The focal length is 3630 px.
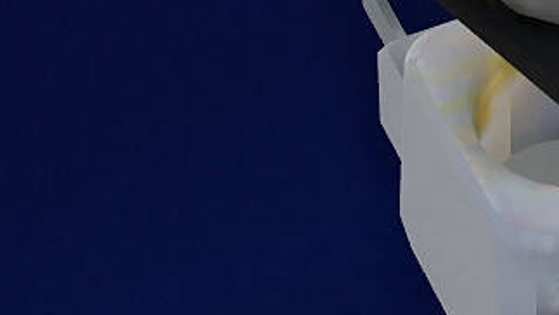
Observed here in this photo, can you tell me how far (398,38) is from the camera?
0.483 meters

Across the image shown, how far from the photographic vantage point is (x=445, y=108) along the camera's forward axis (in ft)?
1.466

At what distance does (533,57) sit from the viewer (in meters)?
0.222

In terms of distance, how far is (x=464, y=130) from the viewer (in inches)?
17.50

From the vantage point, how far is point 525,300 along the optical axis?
44.1 cm

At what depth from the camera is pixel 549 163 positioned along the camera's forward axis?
47.0cm

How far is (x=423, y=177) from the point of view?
1.510 feet
